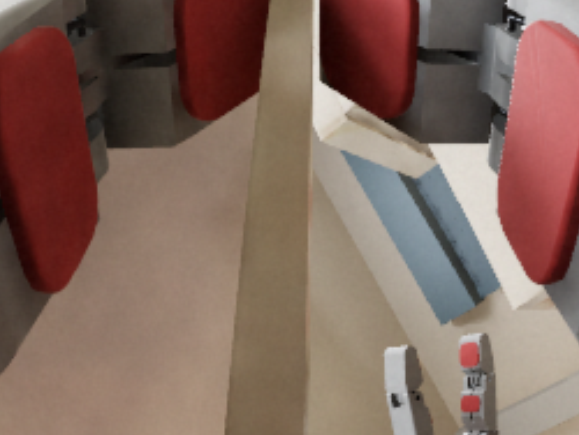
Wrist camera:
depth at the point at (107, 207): 13 cm
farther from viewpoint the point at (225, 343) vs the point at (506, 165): The point at (225, 343)
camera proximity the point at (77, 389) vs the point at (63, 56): The point at (63, 56)
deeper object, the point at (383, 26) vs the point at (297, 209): The point at (383, 26)
